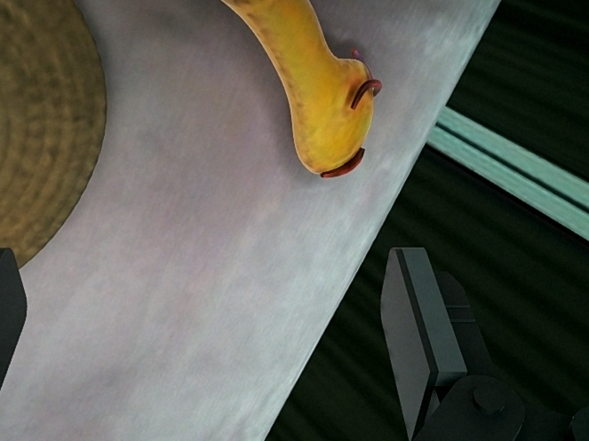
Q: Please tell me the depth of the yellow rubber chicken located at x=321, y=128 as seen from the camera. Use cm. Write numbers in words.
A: Thirty centimetres.
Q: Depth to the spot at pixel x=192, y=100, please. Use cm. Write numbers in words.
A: Twenty-eight centimetres.
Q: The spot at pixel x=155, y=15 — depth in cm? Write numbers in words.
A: Twenty-five centimetres.
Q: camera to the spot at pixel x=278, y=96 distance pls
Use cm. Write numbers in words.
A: Thirty-one centimetres.
